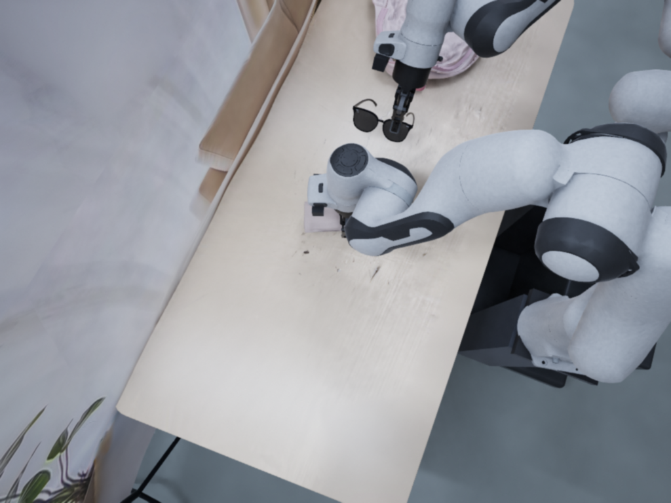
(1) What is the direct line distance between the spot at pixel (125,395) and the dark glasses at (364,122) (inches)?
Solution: The distance is about 34 inches.
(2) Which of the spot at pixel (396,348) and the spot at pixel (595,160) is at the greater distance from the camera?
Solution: The spot at pixel (396,348) is more distant.
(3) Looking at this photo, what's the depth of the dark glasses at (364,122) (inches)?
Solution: It's roughly 42 inches from the lens.
